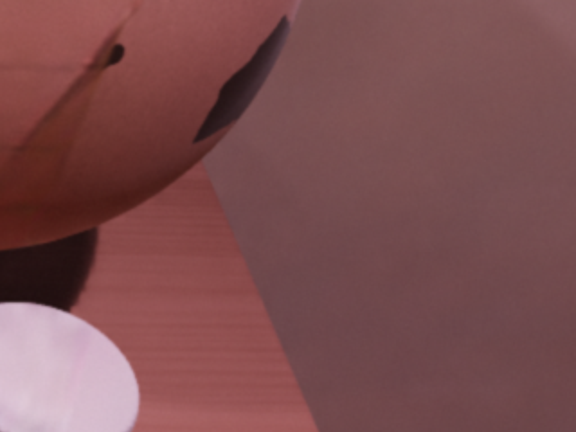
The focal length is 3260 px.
Which has the larger depth value, pixel x=15, y=17 or pixel x=431, y=252?
Answer:
pixel x=431, y=252
Tell which is farther away: pixel x=204, y=71 or pixel x=522, y=110.
Answer:
pixel x=522, y=110
Give the depth of pixel x=294, y=305 relative to the camera.
Answer:
5.2ft
Depth reading at pixel x=396, y=11?
Answer:
4.7ft
Pixel x=321, y=135 — depth?
Answer:
4.9ft
